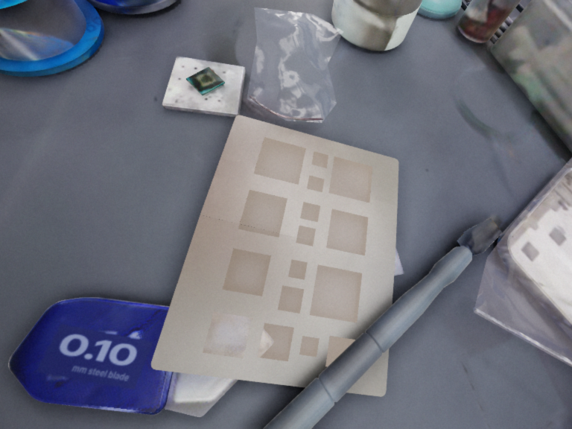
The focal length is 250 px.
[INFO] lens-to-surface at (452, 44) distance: 15.1 cm
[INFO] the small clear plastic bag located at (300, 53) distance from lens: 10.6 cm
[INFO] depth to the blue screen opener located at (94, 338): 8.9 cm
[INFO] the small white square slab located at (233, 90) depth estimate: 12.8 cm
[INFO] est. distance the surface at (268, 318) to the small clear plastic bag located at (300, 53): 10.9 cm
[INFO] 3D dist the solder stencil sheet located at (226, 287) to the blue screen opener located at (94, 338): 4.3 cm
